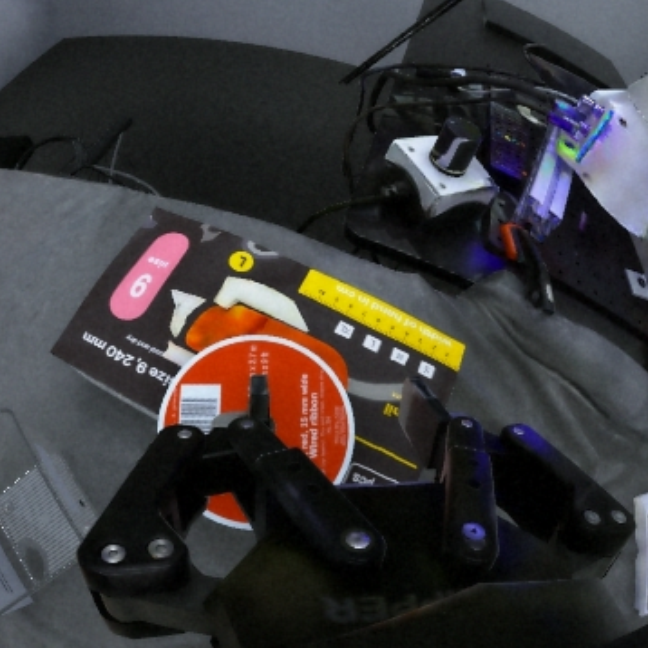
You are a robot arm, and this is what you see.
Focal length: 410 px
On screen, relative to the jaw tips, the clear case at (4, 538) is lower.
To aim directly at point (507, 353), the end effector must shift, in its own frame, down.
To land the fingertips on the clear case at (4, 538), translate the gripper 22.7 centimetres to the left, 13.2 centimetres down and 2.1 centimetres forward.
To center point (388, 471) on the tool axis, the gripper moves 3.9 centimetres to the right and 6.2 centimetres down.
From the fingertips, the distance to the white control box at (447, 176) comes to 26.4 centimetres.
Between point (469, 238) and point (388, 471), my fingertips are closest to point (388, 471).
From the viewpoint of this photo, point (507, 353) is 30.1 centimetres away.
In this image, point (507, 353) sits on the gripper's right.
